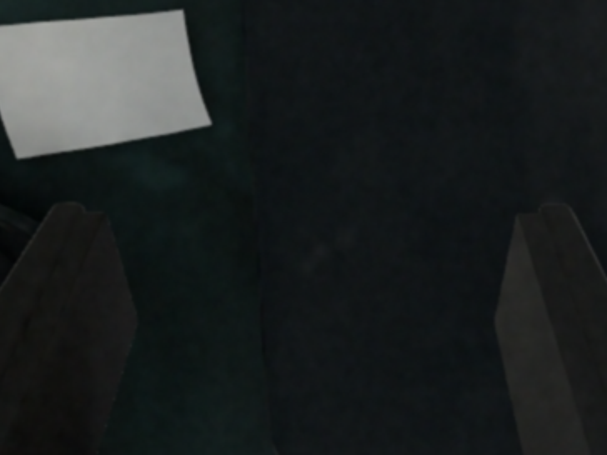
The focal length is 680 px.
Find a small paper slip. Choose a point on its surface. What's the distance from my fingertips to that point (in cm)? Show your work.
Where the fingertips would meet: at (314, 269), depth ≈ 9.8 cm
Small paper slip: at (70, 69), depth ≈ 21.6 cm
Ahead = object depth − fingertip depth = 21.6 − 9.8 = 11.8 cm
Right of the fingertips ≈ -8.3 cm
Down from the fingertips ≈ -5.7 cm
Distance = √(ahead² + right² + down²) = √(11.8² + (-8.3)² + (-5.7)²) = 15.5 cm
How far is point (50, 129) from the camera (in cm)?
22.1
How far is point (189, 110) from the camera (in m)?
0.219
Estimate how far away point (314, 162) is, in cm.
16.6
